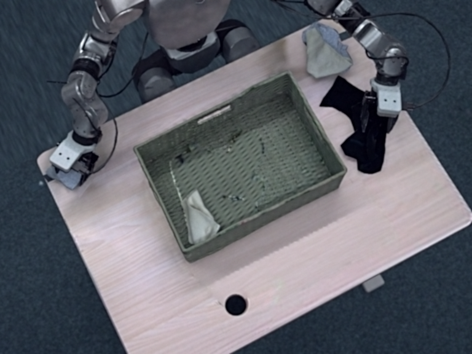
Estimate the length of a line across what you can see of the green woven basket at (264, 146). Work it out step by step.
Actual span: about 40.0 cm
Edges: (160, 206), (321, 124)
Span in pixels = sqrt((321 - 160)^2 + (206 - 124)^2) = 181 px
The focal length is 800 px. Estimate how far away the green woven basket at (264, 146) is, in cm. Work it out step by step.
Distance from the camera = focal length * actual span / span in pixels = 800 * 40.0 / 181 = 176.8 cm
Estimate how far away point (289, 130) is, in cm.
182.4
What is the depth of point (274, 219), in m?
1.754
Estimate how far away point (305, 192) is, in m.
1.656
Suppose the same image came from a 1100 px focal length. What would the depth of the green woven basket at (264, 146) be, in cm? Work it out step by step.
Distance from the camera = focal length * actual span / span in pixels = 1100 * 40.0 / 181 = 243.1 cm
